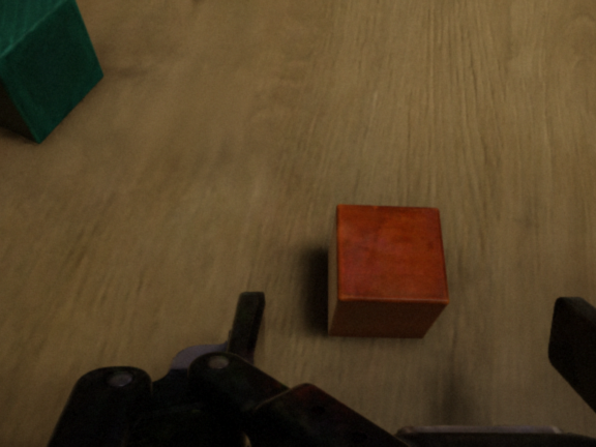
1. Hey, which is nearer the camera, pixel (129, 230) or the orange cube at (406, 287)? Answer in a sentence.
Comparing pixel (129, 230) and the orange cube at (406, 287), the smaller distance from the camera belongs to the orange cube at (406, 287).
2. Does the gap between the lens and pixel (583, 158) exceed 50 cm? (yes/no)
No.
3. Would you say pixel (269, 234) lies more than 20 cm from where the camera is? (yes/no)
Yes.
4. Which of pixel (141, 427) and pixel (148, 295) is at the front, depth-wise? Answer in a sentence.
From the camera's viewpoint, the closer of pixel (141, 427) and pixel (148, 295) is pixel (141, 427).
